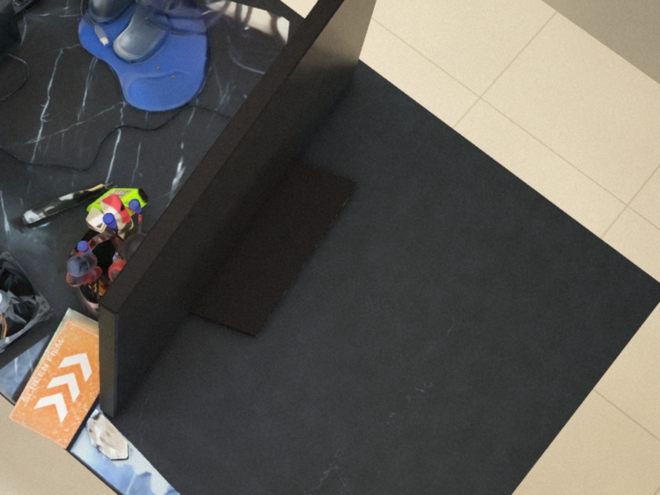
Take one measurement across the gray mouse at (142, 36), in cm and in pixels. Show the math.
Actual size ≈ 6.4 cm
Edge pixels: (127, 24), (156, 48)
Apparent size = √((156 - 127)² + (48 - 24)²) = 38 px
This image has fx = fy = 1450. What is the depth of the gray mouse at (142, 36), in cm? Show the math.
Depth = focal length · actual size / apparent size = 1450 · 6.4 / 38 = 244.2 cm
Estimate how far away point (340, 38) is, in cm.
214.0
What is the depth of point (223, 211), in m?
2.053
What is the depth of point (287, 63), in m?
1.952
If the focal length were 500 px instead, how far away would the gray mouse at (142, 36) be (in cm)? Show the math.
Depth = focal length · actual size / apparent size = 500 · 6.4 / 38 = 84.2 cm
